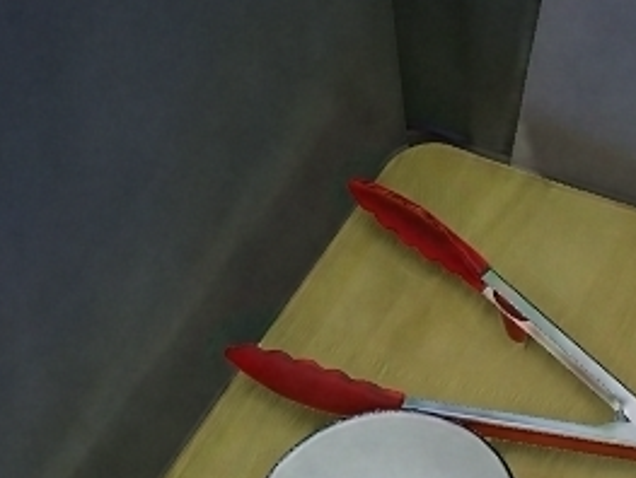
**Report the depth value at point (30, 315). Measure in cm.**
approx. 67.3 cm

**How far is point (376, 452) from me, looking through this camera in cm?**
approx. 86.0 cm

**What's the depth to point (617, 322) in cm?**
approx. 93.2 cm

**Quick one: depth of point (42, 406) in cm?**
approx. 72.1 cm

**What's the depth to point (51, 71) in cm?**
approx. 61.6 cm

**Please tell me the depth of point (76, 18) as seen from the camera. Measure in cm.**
approx. 62.4 cm

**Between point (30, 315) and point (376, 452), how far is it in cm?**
approx. 24.6 cm

